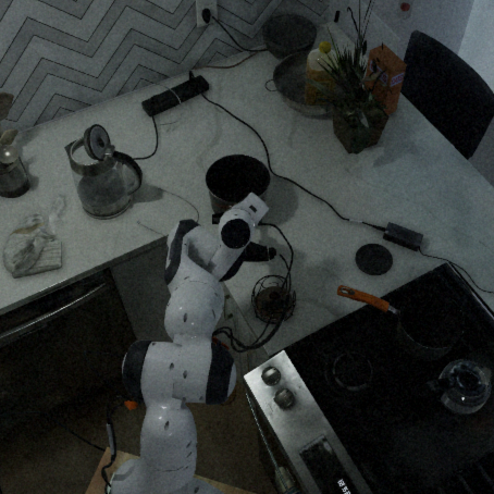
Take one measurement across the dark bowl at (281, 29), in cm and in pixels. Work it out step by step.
True size ≈ 19.8 cm
Edges: (264, 43), (314, 25)
Apparent size = √((314 − 264)² + (43 − 25)²) = 53 px
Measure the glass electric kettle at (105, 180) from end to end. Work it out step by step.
True size ≈ 24.8 cm
Edges: (74, 141), (126, 205)
Apparent size = √((126 − 74)² + (205 − 141)²) = 82 px
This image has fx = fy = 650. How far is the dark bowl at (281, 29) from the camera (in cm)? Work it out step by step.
Distance = focal length × true size / apparent size = 650 × 19.8 / 53 = 242.8 cm
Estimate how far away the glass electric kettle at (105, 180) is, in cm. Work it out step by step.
Distance = focal length × true size / apparent size = 650 × 24.8 / 82 = 196.6 cm
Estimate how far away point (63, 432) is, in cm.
255.8
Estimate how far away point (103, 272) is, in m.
2.011
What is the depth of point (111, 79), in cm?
225.6
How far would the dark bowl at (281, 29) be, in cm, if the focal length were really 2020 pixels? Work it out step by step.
Distance = focal length × true size / apparent size = 2020 × 19.8 / 53 = 754.6 cm
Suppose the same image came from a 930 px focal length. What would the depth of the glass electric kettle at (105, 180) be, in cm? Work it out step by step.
Distance = focal length × true size / apparent size = 930 × 24.8 / 82 = 281.3 cm
